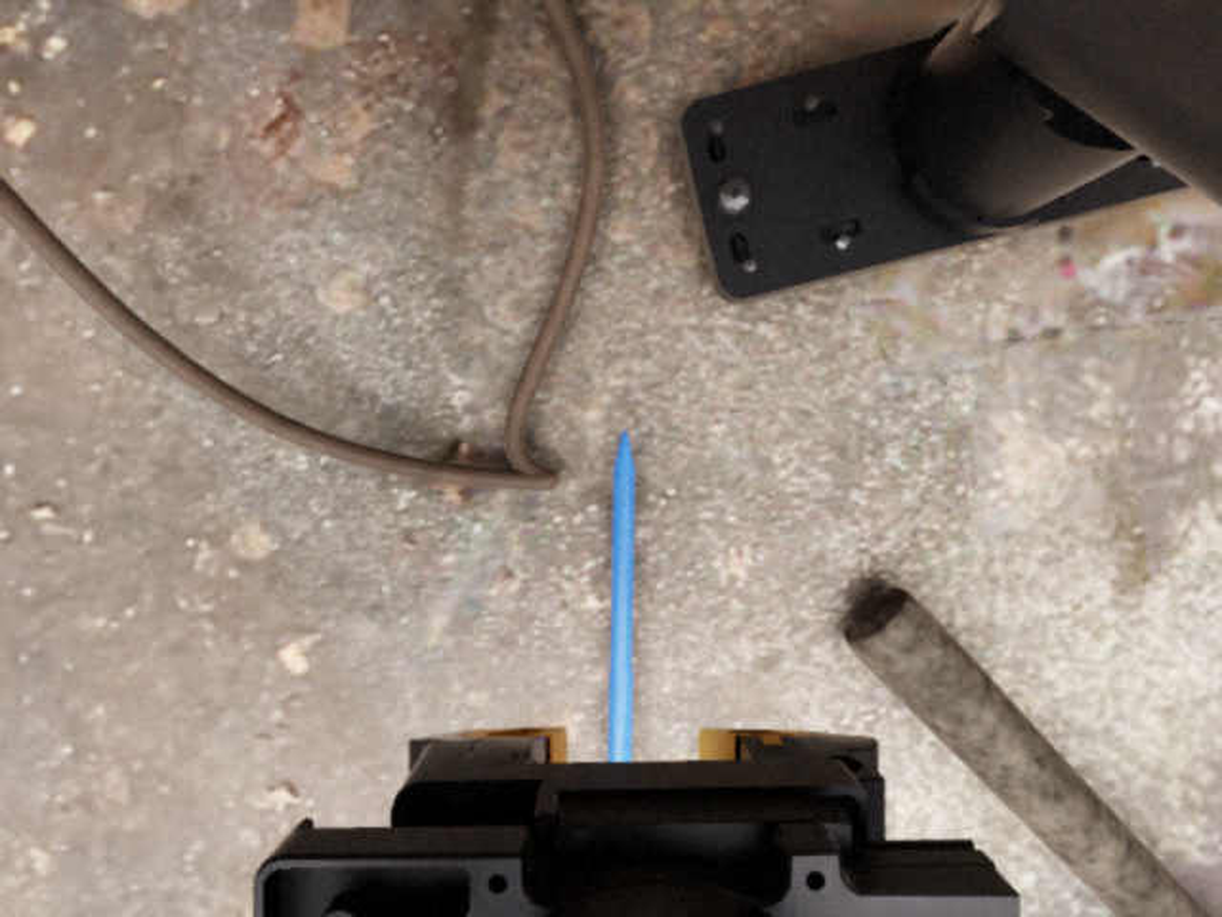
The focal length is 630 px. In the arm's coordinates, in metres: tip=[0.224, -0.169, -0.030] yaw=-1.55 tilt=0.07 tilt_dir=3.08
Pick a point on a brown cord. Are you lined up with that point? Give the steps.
Brown cord: pixel (132, 329)
Where the gripper would land: (628, 676)
Gap right in the image ≈ -0.161 m
Gap up in the image ≈ 0.124 m
Image right, in the arm's axes = (cos(yaw), sin(yaw)) = (cos(-1.55), sin(-1.55)) = (0.021, -1.000)
Image up, in the arm's axes = (-sin(yaw), cos(yaw)) = (1.000, 0.021)
Move = gap right · image right + gap up · image up = -0.161 · (0.021, -1.000) + 0.124 · (1.000, 0.021) = (0.121, 0.164) m
New position = tip + move = (0.224, -0.169) + (0.121, 0.164) = (0.345, -0.005) m
Distance to move = √(0.121² + 0.164²) = 0.204 m
Lined up (within 0.02 m)? 0.204 ≥ 0.02, so no
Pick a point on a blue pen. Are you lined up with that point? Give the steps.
Blue pen: pixel (619, 619)
Where the gripper would land: (628, 676)
Gap right in the image ≈ -0.004 m
Gap up in the image ≈ 0.022 m
Image right, in the arm's axes = (cos(yaw), sin(yaw)) = (cos(-1.55), sin(-1.55)) = (0.021, -1.000)
Image up, in the arm's axes = (-sin(yaw), cos(yaw)) = (1.000, 0.021)
Move = gap right · image right + gap up · image up = -0.004 · (0.021, -1.000) + 0.022 · (1.000, 0.021) = (0.022, 0.004) m
New position = tip + move = (0.224, -0.169) + (0.022, 0.004) = (0.246, -0.165) m
Distance to move = √(0.022² + 0.004²) = 0.022 m
Lined up (within 0.02 m)? 0.022 ≥ 0.02, so no
